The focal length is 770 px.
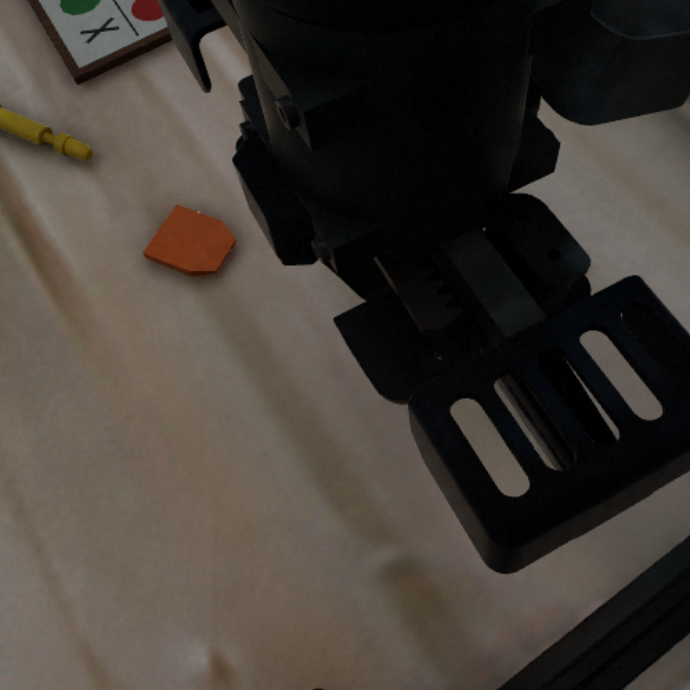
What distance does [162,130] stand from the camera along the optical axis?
36.5 centimetres

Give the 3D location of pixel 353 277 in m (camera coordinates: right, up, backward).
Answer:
(0.003, 0.022, -0.244)

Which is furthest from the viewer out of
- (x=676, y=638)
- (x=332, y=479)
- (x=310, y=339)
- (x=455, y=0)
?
(x=310, y=339)

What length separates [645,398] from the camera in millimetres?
286

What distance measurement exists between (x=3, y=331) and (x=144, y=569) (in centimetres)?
12.2

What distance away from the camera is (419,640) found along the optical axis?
25.7cm

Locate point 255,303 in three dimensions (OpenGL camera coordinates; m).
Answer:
(-0.037, 0.017, -0.318)

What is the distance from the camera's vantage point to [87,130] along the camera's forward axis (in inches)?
14.53

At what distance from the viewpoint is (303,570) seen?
0.270 meters

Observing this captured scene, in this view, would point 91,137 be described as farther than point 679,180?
Yes

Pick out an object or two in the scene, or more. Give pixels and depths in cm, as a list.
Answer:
- wedge (209, 248): 32.6 cm

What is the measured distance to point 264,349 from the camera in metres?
0.309

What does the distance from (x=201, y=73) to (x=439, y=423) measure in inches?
4.84

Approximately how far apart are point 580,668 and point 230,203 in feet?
0.749

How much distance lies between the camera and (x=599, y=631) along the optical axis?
0.235 metres

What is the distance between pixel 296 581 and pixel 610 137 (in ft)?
0.759

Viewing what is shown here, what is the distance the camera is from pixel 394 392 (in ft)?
0.587

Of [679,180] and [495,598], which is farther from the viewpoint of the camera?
[679,180]
